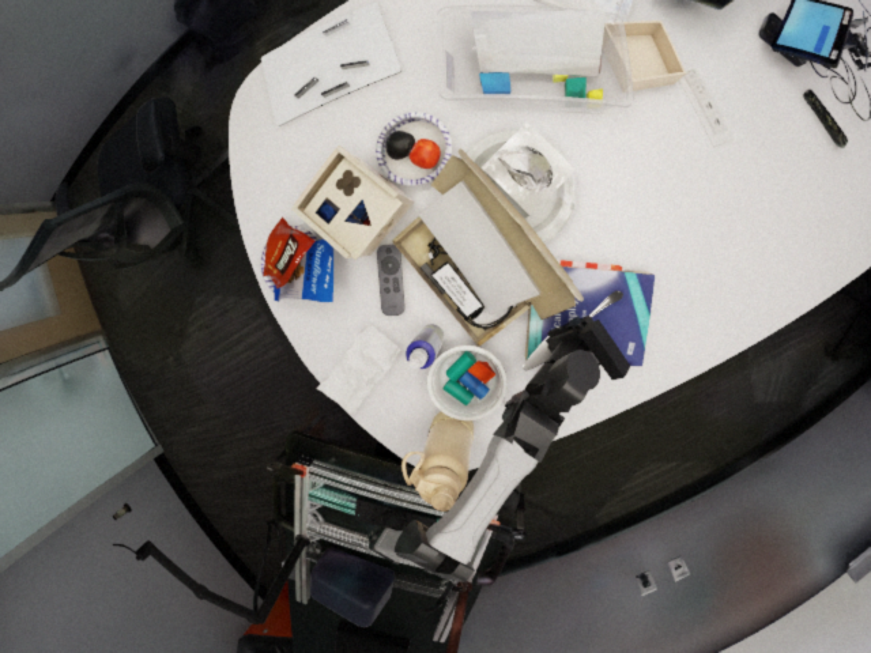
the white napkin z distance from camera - 818mm
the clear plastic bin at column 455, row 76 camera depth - 621mm
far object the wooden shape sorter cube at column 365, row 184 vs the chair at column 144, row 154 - the chair
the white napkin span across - 91mm
